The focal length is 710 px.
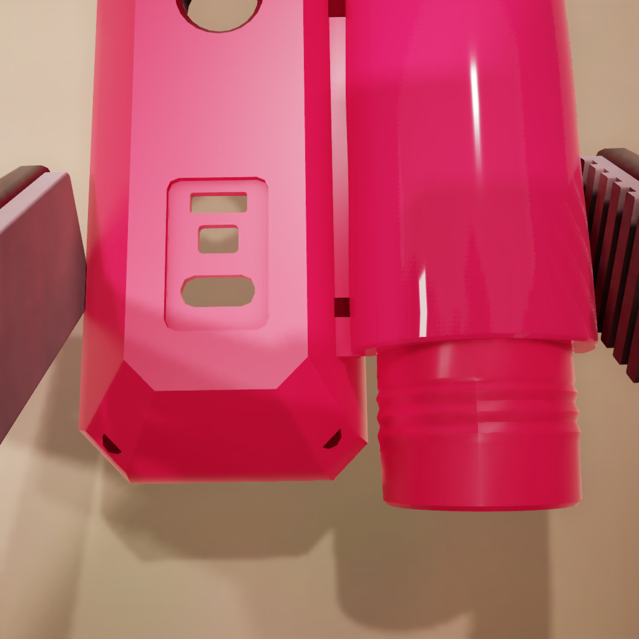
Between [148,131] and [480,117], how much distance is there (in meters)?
0.042

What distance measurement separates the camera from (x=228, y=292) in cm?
12.9

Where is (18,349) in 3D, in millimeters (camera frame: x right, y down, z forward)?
(-33, 3, 78)

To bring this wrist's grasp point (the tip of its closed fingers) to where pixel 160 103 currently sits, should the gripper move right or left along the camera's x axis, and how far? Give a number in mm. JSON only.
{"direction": "left", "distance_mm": 21}

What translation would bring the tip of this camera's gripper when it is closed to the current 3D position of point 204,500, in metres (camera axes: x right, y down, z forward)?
(-0.021, 0.048, 0.015)

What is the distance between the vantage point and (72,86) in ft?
0.448

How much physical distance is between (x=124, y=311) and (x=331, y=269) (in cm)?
2.7

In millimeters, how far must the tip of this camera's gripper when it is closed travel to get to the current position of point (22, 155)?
65

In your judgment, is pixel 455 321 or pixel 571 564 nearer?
pixel 455 321

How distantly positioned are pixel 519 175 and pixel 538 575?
71 mm

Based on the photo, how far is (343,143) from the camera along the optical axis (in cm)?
9.8

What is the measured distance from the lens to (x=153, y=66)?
0.094 m

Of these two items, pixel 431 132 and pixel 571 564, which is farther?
pixel 571 564

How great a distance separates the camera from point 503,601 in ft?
0.390

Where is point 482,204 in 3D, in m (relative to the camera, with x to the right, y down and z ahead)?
(0.019, -0.013, 0.083)

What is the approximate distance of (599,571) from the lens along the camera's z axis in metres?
0.119

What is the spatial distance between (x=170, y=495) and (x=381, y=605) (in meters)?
0.041

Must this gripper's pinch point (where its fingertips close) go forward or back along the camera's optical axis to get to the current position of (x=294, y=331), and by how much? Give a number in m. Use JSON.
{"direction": "back", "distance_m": 0.020}

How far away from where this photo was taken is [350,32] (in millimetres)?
98

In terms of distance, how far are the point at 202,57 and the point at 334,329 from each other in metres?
0.040

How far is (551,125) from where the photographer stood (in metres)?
0.088

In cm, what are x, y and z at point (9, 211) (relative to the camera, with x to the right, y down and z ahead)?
(-3.5, -1.2, 8.1)

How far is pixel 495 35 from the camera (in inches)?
3.43

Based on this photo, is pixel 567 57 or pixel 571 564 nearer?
pixel 567 57
